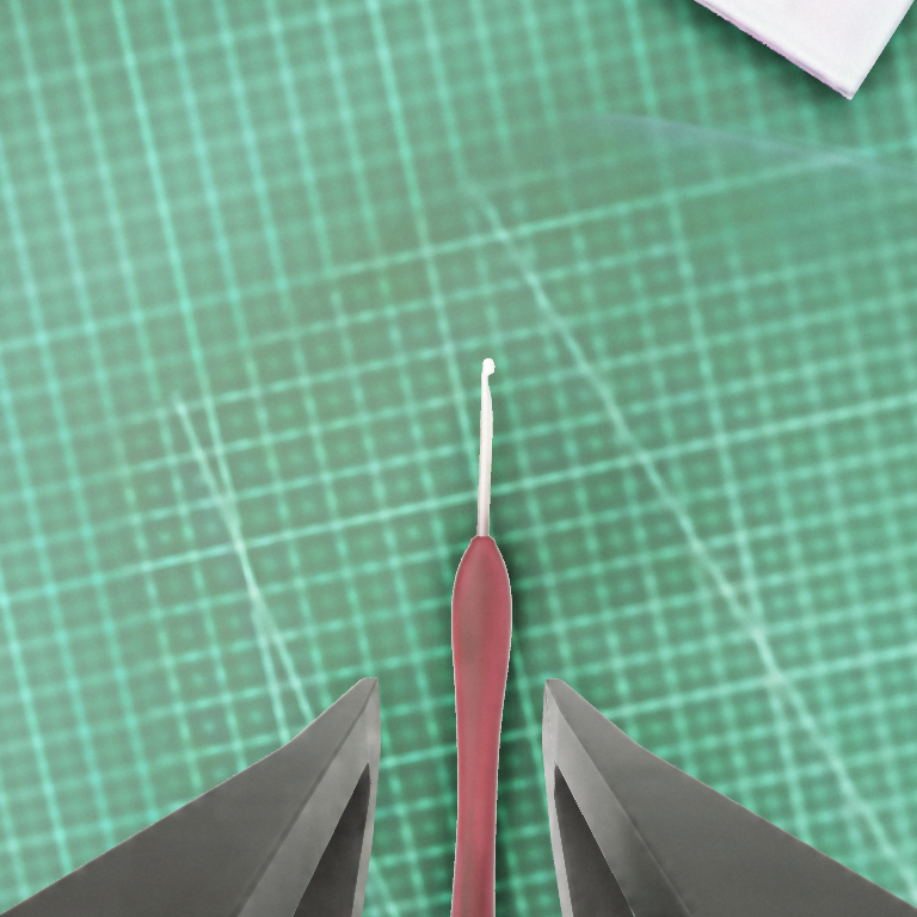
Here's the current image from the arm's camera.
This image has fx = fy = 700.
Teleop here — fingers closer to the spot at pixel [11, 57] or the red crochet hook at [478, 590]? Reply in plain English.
The closer one is the red crochet hook at [478, 590].
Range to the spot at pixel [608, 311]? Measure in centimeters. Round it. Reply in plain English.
Maybe 14 cm.
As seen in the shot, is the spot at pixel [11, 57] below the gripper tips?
No.
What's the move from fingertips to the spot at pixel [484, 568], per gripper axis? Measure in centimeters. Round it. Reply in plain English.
The move is 0 cm right, 2 cm up and 2 cm forward.
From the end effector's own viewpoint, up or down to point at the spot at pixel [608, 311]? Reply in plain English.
Up from the camera's view.
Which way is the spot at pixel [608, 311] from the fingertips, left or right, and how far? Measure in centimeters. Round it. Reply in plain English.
Estimate: 3 cm right.
